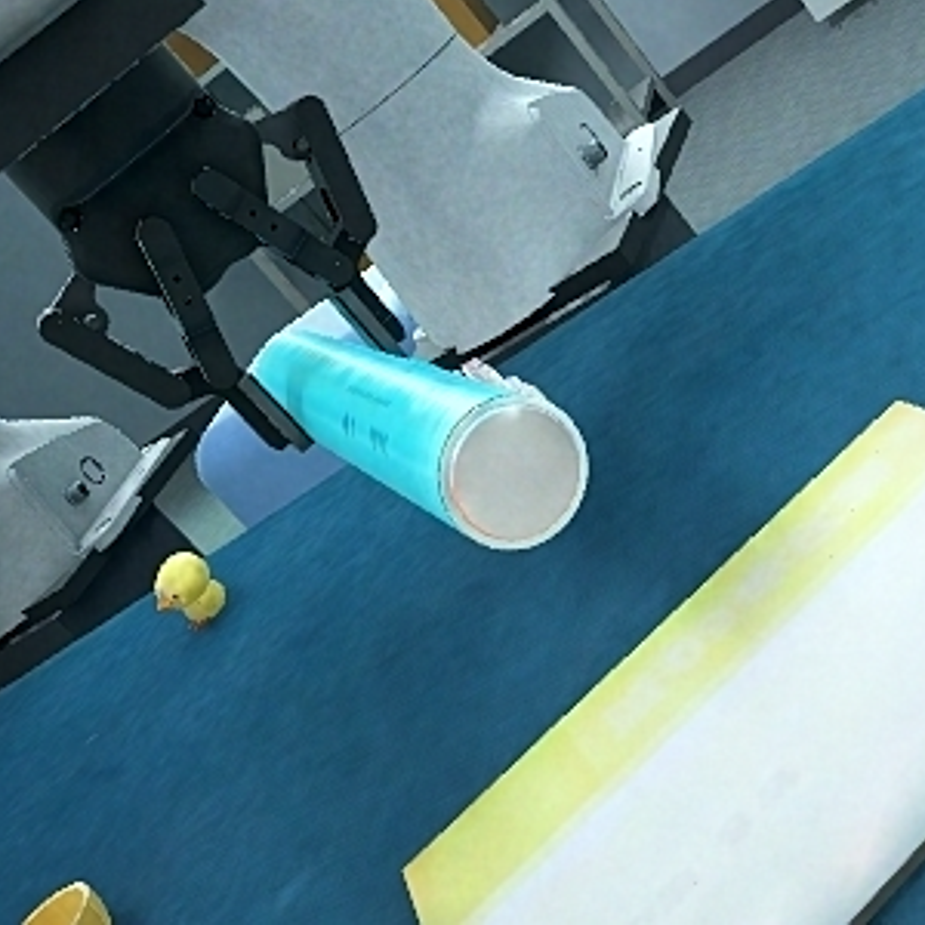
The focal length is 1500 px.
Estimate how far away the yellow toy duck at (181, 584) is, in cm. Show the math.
Real span ≈ 3.6 cm
Opposite edges: (160, 572), (219, 607)
Span in the image = √((219 − 160)² + (607 − 572)²) = 69 px
Distance = focal length × real span ÷ span in the image = 1500 × 3.6 ÷ 69 = 78.3 cm
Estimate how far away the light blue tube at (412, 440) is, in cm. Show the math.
Real span ≈ 4.1 cm
Opposite edges: (385, 484), (456, 370)
Span in the image = √((456 − 385)² + (484 − 370)²) = 134 px
Distance = focal length × real span ÷ span in the image = 1500 × 4.1 ÷ 134 = 45.9 cm
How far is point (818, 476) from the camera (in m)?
0.472
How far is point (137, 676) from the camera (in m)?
0.796
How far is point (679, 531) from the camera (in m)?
0.515
